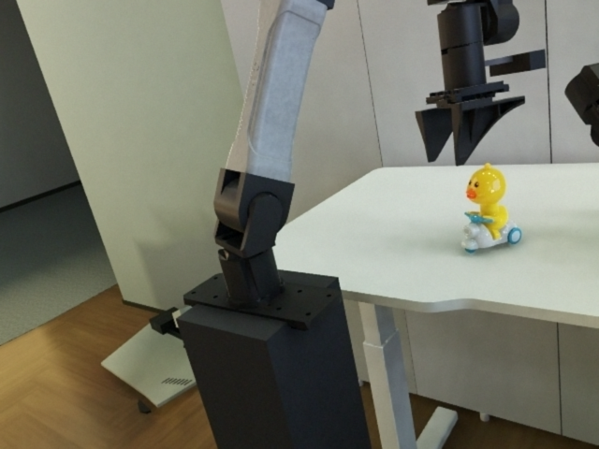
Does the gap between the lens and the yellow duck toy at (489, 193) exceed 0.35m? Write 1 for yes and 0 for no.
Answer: 1
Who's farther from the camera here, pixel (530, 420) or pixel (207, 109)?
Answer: Looks like pixel (207, 109).
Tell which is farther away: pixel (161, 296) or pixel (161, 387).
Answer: Pixel (161, 296) is further.
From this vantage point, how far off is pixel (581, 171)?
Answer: Depth: 0.96m.
